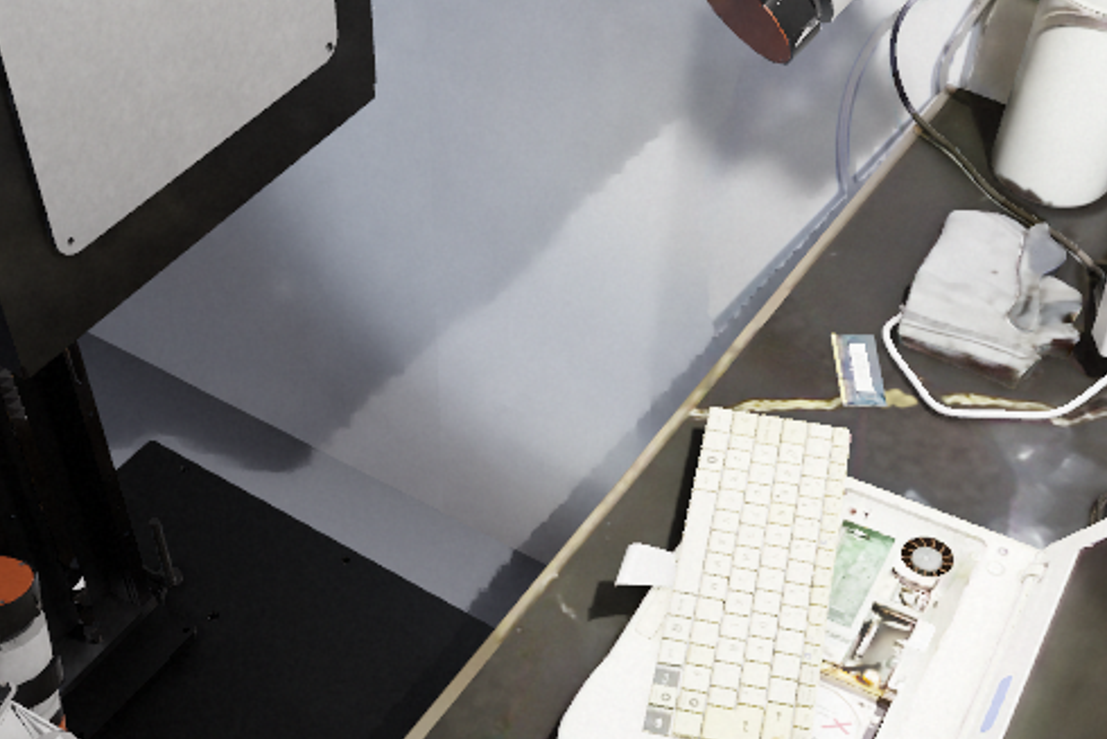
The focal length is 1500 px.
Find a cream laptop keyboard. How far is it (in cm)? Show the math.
Position in the image: (742, 638)
Opposite edges: (621, 566), (828, 593)
Size in the image = √((828 - 621)² + (593 - 566)²) = 209 px
Actual size ≈ 12.2 cm
Depth = focal length · actual size / size in the image = 1500 · 12.2 / 209 = 87.6 cm
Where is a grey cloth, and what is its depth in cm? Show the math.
Position in the image: (1001, 297)
Opposite edges: (924, 263), (1073, 323)
Size in the image = √((1073 - 924)² + (323 - 263)²) = 161 px
Actual size ≈ 11.1 cm
Depth = focal length · actual size / size in the image = 1500 · 11.1 / 161 = 103.4 cm
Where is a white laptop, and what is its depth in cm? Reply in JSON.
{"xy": [992, 640], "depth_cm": 86.2}
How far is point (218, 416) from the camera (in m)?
2.19
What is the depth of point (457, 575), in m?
2.04
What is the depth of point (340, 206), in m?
1.76
